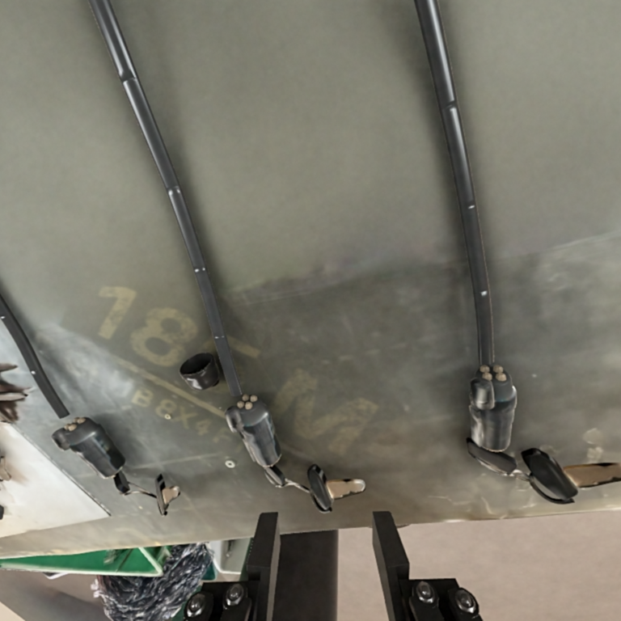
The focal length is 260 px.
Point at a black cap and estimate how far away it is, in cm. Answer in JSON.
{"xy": [201, 378], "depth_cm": 14.4}
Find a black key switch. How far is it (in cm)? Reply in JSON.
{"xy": [497, 386], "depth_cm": 12.6}
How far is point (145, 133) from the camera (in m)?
0.108
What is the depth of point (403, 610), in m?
0.077
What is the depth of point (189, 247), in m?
0.129
